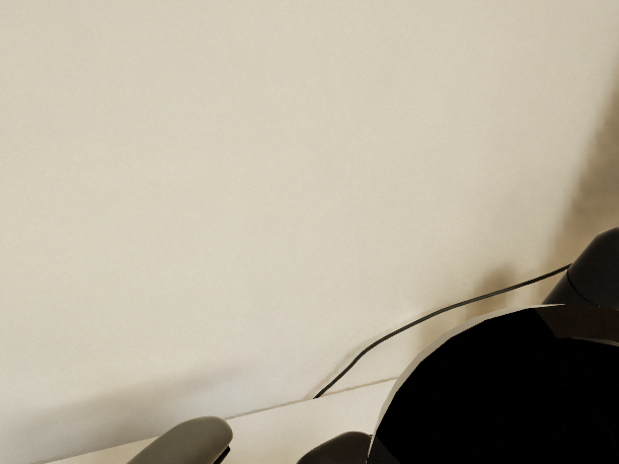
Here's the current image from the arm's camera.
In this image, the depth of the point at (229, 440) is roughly 16.3 cm.
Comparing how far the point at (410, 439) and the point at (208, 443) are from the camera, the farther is the point at (208, 443).
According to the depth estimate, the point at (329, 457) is 8.0 cm from the camera.
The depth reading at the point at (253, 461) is 34.4 cm.
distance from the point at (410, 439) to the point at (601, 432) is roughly 0.7 cm
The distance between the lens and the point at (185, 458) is 15.6 cm.
